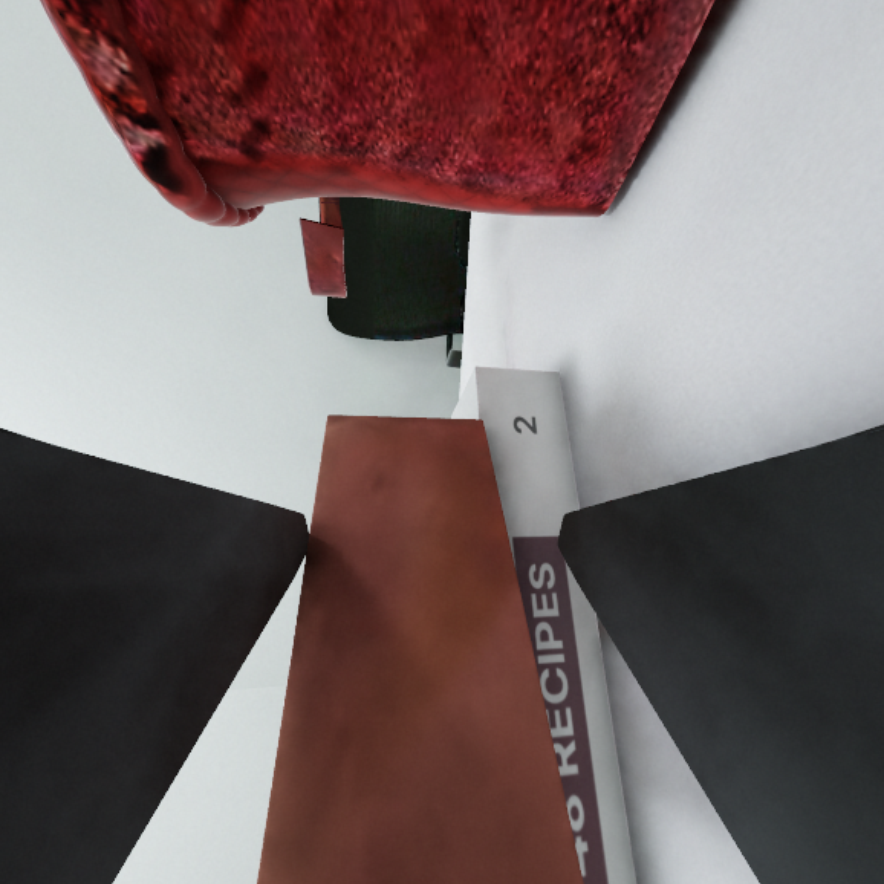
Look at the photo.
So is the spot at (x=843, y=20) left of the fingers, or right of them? right
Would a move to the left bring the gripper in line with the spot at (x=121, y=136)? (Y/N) Y
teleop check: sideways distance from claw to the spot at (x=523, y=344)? 57 millimetres to the right
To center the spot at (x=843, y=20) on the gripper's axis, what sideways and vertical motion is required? 76 millimetres to the right, then 106 millimetres up
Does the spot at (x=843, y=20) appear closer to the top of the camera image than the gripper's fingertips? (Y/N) Y
